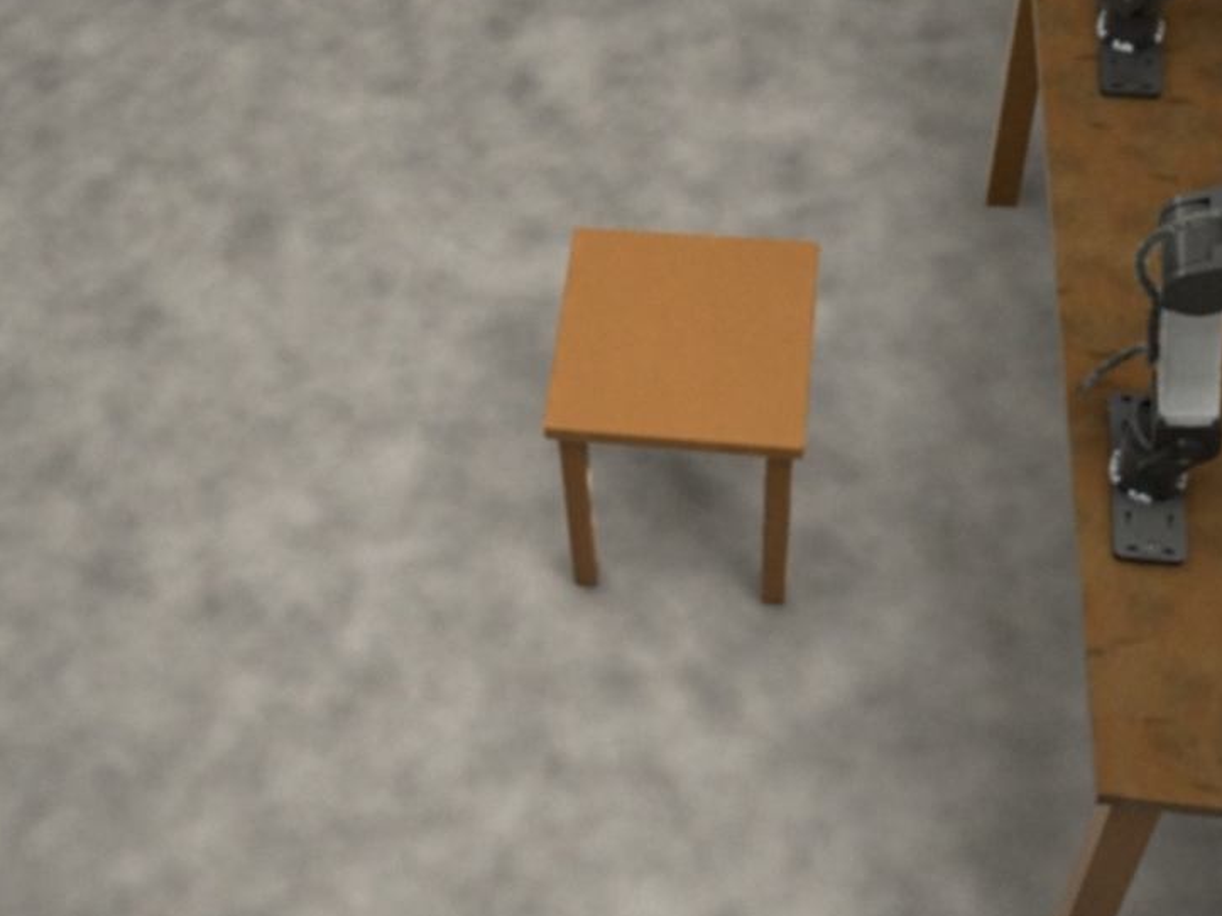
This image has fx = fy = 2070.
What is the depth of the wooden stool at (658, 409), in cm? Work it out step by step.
Actual span ≈ 32.2 cm
Opposite edges: (546, 399), (805, 424)
Span in the image = sqrt((805 - 546)^2 + (424 - 399)^2) = 260 px
Depth = focal length * actual span / span in the image = 2070 * 32.2 / 260 = 256.4 cm
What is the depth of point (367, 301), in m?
3.29
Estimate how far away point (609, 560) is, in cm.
296.2
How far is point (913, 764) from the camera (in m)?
2.72
